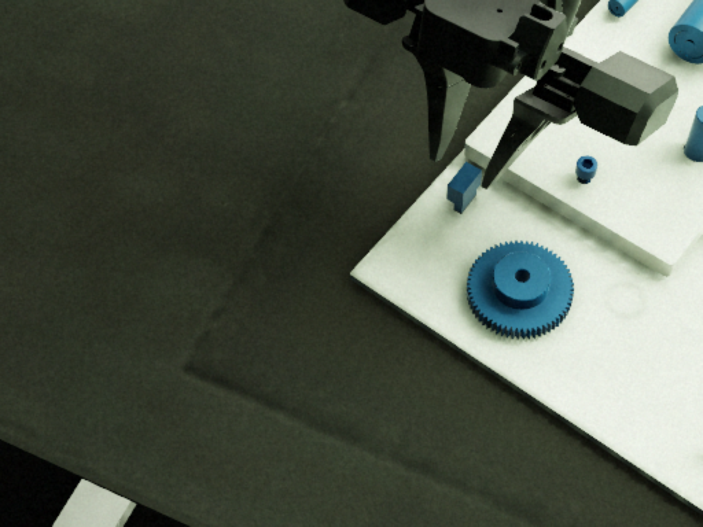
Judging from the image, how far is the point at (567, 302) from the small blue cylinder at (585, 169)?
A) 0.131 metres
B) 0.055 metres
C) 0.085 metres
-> C)
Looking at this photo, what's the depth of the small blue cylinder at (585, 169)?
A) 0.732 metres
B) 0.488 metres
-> A)
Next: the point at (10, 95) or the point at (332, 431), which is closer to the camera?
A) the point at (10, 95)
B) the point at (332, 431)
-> B)
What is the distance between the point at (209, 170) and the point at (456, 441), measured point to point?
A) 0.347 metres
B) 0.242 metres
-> B)
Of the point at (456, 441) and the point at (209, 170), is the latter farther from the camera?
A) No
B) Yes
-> B)
